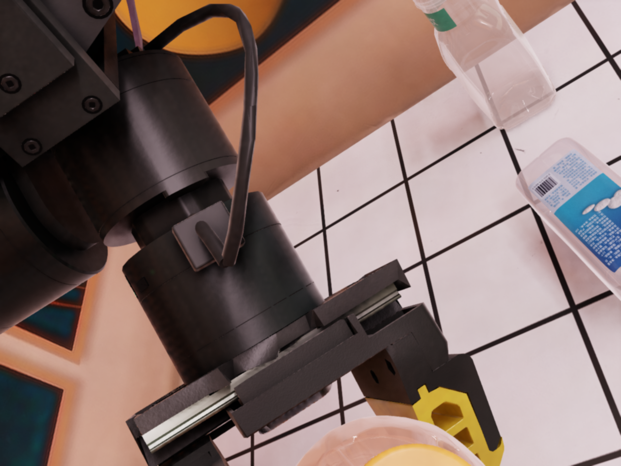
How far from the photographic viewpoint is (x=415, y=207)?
597 millimetres

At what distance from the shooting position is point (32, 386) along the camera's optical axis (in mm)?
601

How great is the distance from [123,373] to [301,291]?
0.528m

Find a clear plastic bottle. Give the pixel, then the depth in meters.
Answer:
(494, 51), 0.505 meters

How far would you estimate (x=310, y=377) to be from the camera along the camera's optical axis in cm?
20.0

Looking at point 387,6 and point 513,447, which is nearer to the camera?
point 513,447

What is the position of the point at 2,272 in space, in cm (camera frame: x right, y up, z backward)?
(-10.5, -1.3, -22.2)

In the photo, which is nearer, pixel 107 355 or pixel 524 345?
pixel 524 345

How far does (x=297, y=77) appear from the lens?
72.6 centimetres

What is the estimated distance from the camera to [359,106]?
760mm

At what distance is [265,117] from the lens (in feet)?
2.507

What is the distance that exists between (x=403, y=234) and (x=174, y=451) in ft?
1.326

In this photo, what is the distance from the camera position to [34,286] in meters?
0.229

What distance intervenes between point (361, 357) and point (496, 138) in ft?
1.364

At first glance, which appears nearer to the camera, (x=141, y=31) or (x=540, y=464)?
(x=540, y=464)

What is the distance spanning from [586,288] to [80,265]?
345 millimetres

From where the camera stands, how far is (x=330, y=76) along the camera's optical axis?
0.728 m

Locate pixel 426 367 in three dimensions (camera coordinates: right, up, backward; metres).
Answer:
(0.037, -0.043, -0.209)
